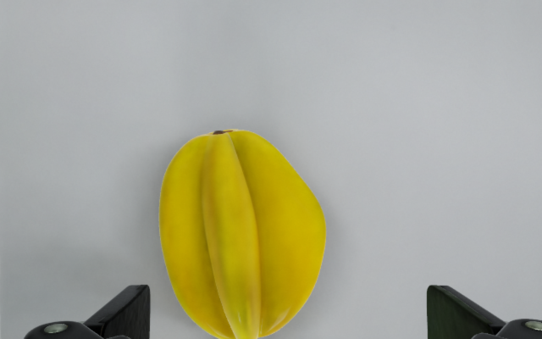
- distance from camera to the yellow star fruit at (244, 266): 19 cm
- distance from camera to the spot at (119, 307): 12 cm
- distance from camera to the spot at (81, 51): 25 cm
